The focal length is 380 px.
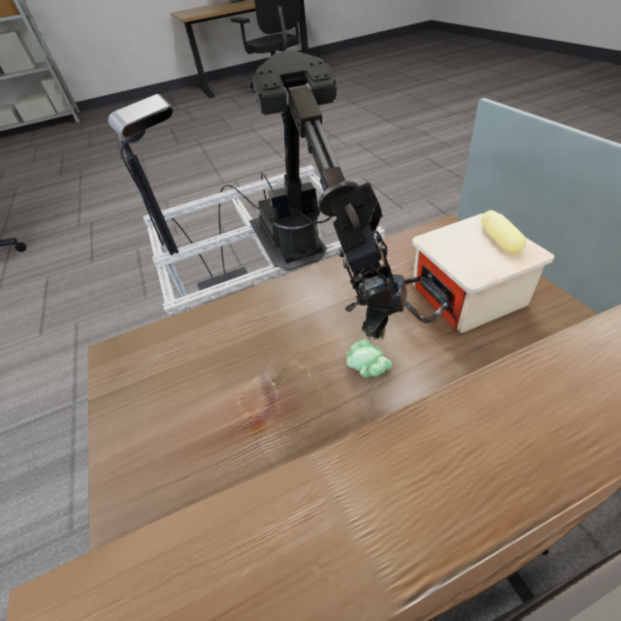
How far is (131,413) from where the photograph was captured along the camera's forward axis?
0.581m

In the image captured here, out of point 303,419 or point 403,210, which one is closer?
point 303,419

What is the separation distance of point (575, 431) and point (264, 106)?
503 mm

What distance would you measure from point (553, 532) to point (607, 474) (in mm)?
77

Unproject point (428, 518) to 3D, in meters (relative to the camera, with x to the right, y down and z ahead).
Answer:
(0.100, 0.177, 0.323)

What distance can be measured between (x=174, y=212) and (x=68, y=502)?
0.995 metres

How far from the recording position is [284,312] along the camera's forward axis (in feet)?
2.292

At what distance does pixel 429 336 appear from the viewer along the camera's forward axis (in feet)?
2.043

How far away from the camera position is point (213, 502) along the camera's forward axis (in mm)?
352

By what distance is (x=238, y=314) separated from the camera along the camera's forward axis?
2.325ft

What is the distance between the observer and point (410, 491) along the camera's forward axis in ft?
1.113

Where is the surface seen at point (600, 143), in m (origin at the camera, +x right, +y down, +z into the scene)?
(0.698, -0.404, 0.916)

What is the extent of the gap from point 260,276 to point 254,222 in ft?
0.658

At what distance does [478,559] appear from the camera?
0.980 ft

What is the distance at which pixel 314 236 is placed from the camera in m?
0.783

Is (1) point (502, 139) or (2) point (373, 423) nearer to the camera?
(2) point (373, 423)

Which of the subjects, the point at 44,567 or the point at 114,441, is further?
the point at 44,567
